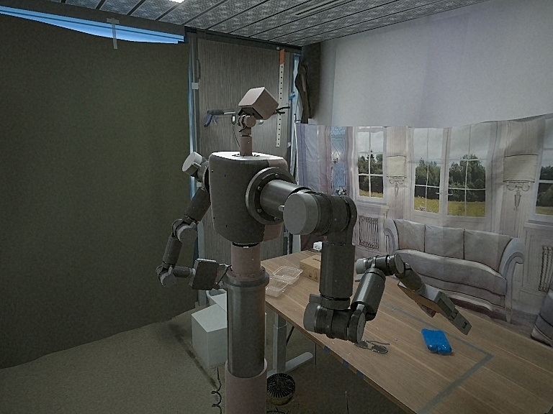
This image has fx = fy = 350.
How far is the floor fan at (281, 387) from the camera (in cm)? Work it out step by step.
Actual size: about 19.8 cm
Edges: (281, 373), (281, 405)
Apparent size = 405 - 373 = 32 px
Distance = focal length * actual size / apparent size = 350 * 19.8 / 32 = 216.6 cm
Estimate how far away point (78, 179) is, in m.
2.50
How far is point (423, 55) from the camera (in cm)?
245.3
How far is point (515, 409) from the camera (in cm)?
108.9
